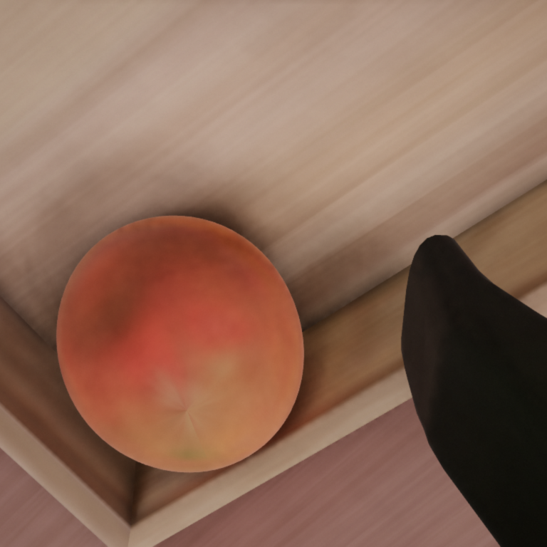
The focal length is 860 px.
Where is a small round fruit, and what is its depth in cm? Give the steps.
Location: (165, 329)
Edge pixels: (180, 215), (180, 472)
Span in the image = 472 - 215 = 257 px
Real span ≈ 5.3 cm
Distance = focal length · real span / span in the image = 860 · 5.3 / 257 = 17.7 cm
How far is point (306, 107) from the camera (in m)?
0.183
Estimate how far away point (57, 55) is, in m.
0.178
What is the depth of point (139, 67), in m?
0.179
